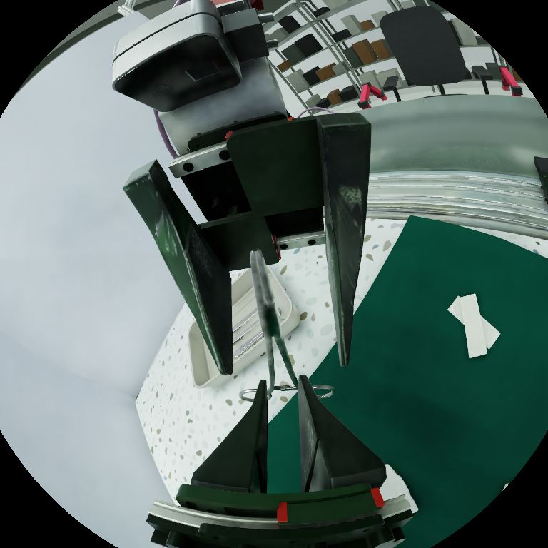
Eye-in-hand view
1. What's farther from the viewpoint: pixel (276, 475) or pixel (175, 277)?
pixel (276, 475)
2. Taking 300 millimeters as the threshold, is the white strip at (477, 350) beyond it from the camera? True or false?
false
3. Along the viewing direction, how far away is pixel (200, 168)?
95 millimeters
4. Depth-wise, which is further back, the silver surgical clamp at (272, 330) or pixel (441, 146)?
pixel (441, 146)
